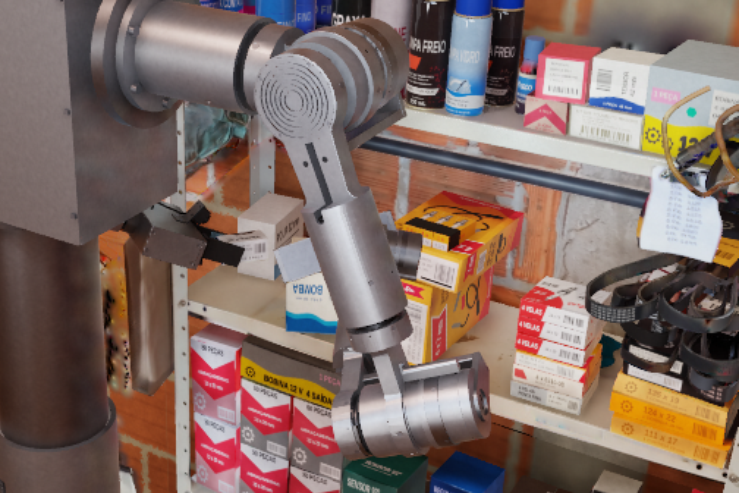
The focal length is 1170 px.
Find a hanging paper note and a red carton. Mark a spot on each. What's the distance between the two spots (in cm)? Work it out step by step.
Hanging paper note: pixel (676, 222), depth ~ 142.4 cm
Red carton: pixel (571, 75), depth ~ 144.4 cm
Difference in the image plane ~ 21.9 cm
Depth difference = 144.4 - 142.4 = 2.0 cm
Distance = sqrt(difference in the image plane**2 + depth difference**2) = sqrt(21.9**2 + 2.0**2) = 22.0 cm
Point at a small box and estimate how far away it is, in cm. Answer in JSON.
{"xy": [252, 238], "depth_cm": 169.6}
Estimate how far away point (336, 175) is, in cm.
103.4
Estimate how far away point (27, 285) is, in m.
1.32
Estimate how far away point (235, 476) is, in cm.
203.5
